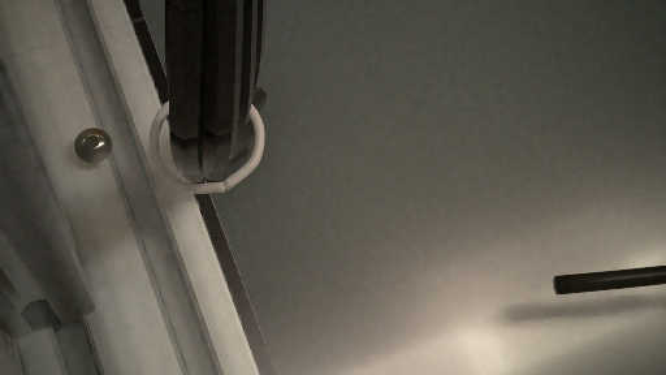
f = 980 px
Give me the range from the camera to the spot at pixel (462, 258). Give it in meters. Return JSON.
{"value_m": 0.282}

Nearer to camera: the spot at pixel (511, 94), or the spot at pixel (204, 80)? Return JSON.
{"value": "spot at pixel (204, 80)"}

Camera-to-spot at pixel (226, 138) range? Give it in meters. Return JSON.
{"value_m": 0.171}

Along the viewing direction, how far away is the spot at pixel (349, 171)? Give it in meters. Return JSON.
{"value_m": 0.286}

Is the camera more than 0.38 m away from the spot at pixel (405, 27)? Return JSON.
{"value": false}

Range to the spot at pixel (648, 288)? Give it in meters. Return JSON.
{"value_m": 0.287}

